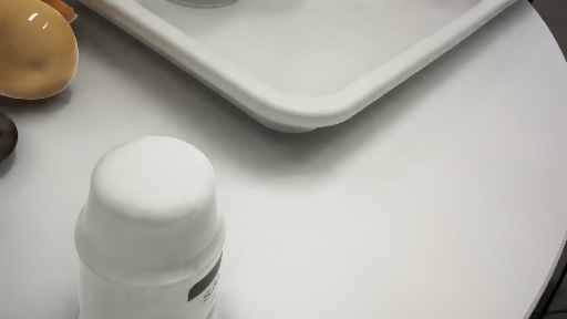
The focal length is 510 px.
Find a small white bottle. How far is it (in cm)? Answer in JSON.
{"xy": [174, 240], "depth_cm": 11.8}
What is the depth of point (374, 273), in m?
0.201
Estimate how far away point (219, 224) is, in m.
0.136
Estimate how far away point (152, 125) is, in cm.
24.4
